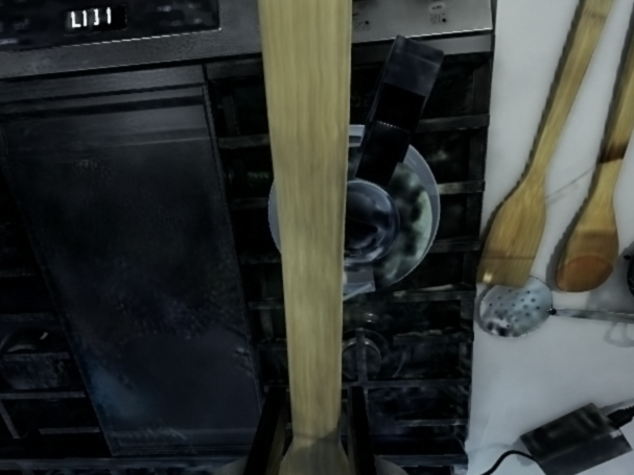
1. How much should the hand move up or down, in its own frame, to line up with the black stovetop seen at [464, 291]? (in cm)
Down 2.9 cm.
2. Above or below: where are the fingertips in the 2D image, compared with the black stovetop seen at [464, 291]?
Below.
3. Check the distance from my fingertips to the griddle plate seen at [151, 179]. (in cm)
25.5 cm.
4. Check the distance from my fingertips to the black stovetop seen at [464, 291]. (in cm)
20.7 cm.
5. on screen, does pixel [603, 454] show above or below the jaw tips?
Below.
